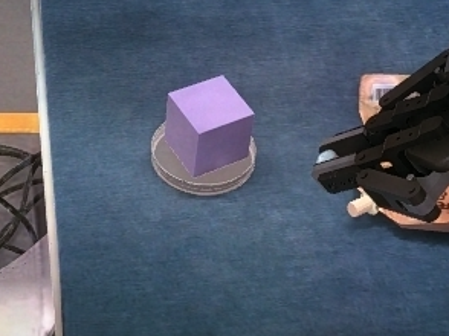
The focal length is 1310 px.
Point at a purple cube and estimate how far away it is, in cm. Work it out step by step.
Location: (213, 126)
Edge pixels: (193, 85), (225, 166)
Size in pixels = sqrt((225 - 193)**2 + (166 - 85)**2) = 87 px
Actual size ~ 6.9 cm
Distance = focal length * actual size / size in pixels = 1310 * 6.9 / 87 = 103.9 cm
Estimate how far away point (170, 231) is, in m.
1.011
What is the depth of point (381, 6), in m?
1.208
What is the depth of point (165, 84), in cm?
111.8
